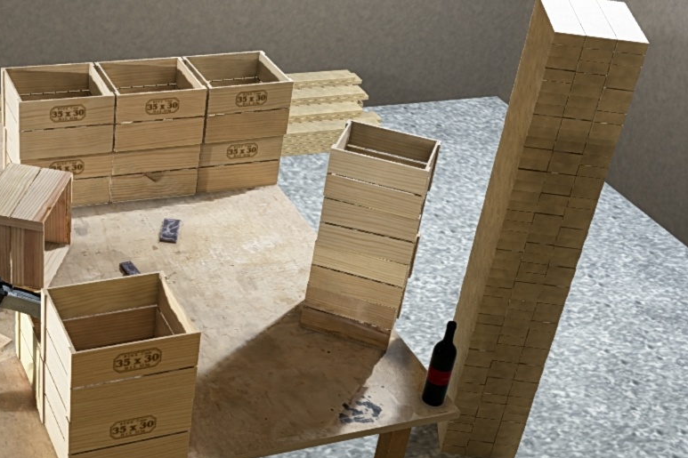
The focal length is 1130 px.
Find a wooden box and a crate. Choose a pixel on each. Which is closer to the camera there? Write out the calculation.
Wooden box: pixel (20, 224), depth ≈ 365.3 cm
Crate: pixel (95, 370), depth ≈ 288.8 cm
Comparison: 288.8 < 365.3
Closer: crate
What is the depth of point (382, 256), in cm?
357.3
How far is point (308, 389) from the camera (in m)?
3.538
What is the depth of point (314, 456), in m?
4.452
